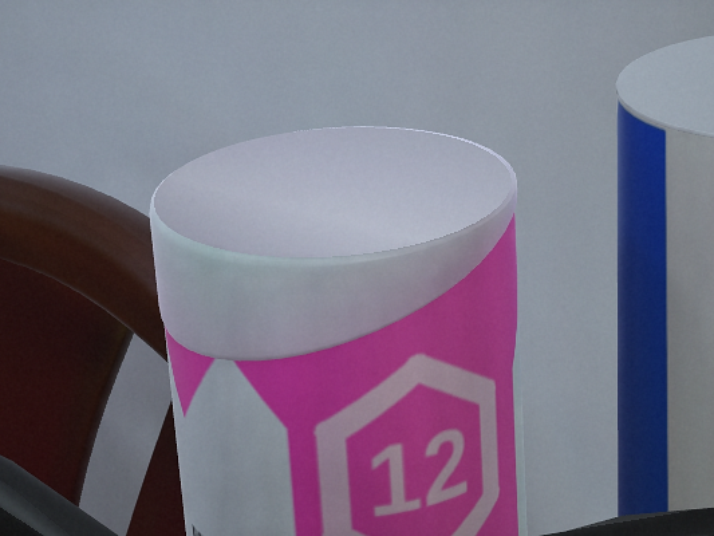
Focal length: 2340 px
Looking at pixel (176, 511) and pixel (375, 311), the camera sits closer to pixel (375, 311).
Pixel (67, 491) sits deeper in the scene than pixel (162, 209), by 472 mm.
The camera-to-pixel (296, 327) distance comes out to 407 mm.
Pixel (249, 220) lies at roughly 419 mm from the camera.
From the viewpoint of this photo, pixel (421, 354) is 412 mm away.
